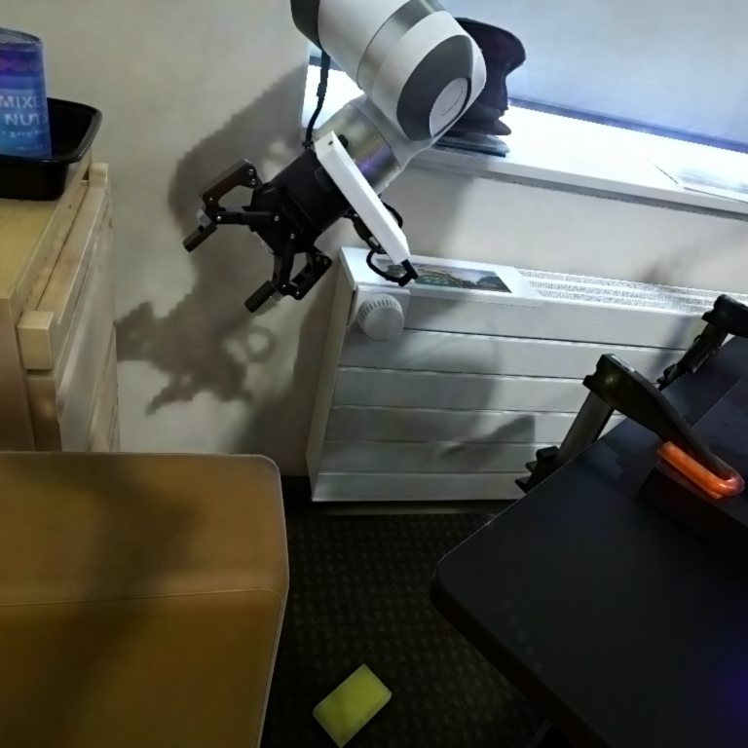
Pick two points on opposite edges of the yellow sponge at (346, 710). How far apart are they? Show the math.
Actual size ≈ 11.6 cm
Edge pixels: (324, 731), (379, 679)
Size in the image = √((379 − 324)² + (731 − 679)²) = 76 px
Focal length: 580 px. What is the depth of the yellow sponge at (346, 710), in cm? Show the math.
Depth = focal length × actual size ÷ size in the image = 580 × 11.6 ÷ 76 = 88.5 cm
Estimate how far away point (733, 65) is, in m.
1.241
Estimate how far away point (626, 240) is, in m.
1.023
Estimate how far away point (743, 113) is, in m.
1.308
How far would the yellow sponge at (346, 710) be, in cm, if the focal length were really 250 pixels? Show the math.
Depth = focal length × actual size ÷ size in the image = 250 × 11.6 ÷ 76 = 38.2 cm
